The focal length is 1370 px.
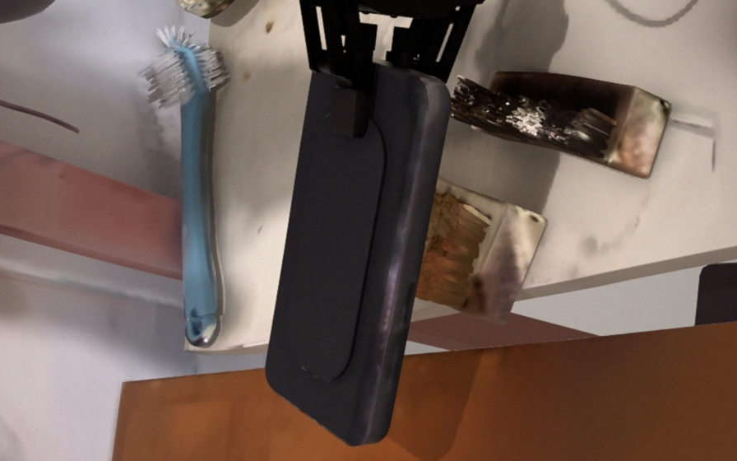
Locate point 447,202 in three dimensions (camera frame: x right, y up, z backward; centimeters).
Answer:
(3.6, 1.3, -62.9)

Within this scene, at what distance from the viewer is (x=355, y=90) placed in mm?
573

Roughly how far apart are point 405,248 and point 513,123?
3.39 inches

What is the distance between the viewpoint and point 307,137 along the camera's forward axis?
0.619 meters

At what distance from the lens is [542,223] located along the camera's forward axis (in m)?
0.646

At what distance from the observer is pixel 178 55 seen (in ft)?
3.036

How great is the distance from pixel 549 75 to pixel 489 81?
45 mm

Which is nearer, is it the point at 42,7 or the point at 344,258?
the point at 344,258

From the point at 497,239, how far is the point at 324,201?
0.087m

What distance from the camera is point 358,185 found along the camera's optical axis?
0.585m

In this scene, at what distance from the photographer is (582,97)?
24.20 inches

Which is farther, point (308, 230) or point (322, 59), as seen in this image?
point (308, 230)

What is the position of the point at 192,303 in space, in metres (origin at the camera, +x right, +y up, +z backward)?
(-0.110, -0.046, -0.856)

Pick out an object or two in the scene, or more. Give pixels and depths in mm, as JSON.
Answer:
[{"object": "black smartphone", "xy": [342, 374], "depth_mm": 598}, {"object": "blue long handled brush", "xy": [192, 69], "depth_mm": 916}, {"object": "dark brush", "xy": [547, 112], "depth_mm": 608}, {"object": "thin cord", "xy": [48, 117], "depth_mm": 838}]

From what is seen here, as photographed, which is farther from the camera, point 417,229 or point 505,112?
point 505,112

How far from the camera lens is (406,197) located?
565 millimetres

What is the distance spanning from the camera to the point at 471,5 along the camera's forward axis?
0.602 m

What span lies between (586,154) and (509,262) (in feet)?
0.231
